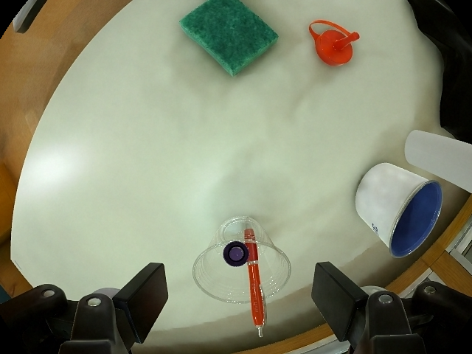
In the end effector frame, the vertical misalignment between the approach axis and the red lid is 7.3 in up.
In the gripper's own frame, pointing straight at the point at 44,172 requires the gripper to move up.
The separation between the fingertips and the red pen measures 4.3 in.
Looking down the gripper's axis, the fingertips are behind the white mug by 2.5 in.
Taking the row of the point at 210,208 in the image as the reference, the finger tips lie below it.
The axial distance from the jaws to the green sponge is 1.7 in.
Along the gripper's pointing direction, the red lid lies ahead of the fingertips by 2.0 in.
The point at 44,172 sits 14.0 in from the gripper's fingertips.
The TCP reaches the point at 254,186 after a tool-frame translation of 0.7 in right, 1.7 in up and 4.8 in forward.
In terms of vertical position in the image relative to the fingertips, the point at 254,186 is further up.
